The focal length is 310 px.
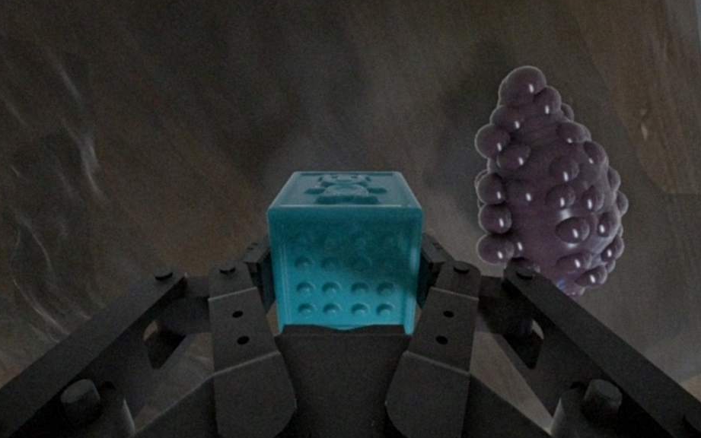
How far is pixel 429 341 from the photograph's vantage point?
0.214 ft

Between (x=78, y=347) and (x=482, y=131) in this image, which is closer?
(x=78, y=347)

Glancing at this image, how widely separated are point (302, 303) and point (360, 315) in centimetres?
2.3

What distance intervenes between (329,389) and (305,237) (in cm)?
5.4

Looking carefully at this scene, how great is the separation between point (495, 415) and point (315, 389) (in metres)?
0.034

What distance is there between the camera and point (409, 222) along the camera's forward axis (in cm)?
10.6

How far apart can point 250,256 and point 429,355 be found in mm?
72

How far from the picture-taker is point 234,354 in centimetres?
6.2

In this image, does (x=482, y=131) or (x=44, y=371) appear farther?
(x=482, y=131)

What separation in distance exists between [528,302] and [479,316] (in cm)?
1.7

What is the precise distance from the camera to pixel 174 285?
9.3 cm

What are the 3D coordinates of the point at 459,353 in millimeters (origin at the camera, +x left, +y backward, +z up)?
(-22, -62, -27)

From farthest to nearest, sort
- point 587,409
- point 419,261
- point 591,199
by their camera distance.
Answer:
point 591,199 → point 419,261 → point 587,409

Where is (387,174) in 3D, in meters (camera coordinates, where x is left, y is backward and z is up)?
(-0.018, -0.150, 0.022)

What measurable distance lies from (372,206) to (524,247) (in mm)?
95

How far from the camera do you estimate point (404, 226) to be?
10.7 cm

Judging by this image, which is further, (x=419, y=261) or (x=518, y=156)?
(x=518, y=156)

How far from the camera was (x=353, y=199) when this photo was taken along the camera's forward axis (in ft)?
0.373

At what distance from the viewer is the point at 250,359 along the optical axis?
2.39 inches

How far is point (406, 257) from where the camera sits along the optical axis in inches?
4.40

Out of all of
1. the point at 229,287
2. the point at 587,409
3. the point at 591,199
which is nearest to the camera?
the point at 587,409

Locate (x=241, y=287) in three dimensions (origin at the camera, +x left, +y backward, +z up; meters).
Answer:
(0.032, -0.091, -0.020)

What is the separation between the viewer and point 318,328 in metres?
0.078
